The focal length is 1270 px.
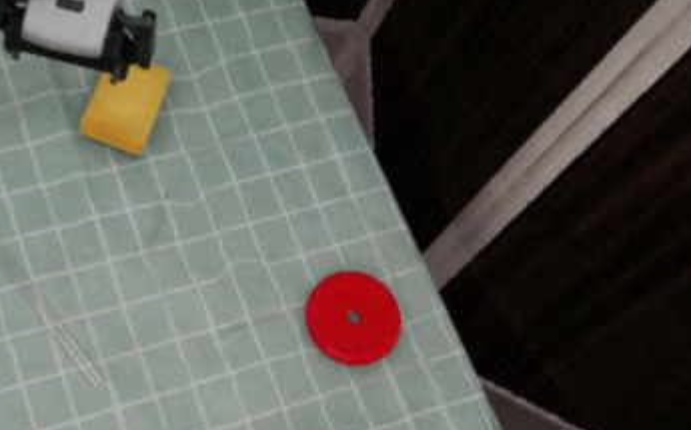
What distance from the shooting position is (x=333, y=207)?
4.339 ft

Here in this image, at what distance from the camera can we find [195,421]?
119.3cm

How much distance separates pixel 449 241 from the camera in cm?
161.5

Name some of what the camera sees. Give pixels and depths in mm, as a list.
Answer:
- clear tube (37,305): 1174 mm
- red disc (343,299): 1270 mm

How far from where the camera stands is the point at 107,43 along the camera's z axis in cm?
98.7

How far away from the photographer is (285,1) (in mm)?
1410

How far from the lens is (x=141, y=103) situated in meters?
1.276

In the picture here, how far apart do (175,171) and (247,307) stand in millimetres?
161

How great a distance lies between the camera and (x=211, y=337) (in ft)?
4.032

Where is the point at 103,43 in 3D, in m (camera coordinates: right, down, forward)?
(-0.186, -0.133, 0.961)

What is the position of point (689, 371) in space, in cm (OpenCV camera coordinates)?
(42.4, 19.3, 161.5)

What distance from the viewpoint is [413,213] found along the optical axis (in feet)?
5.817
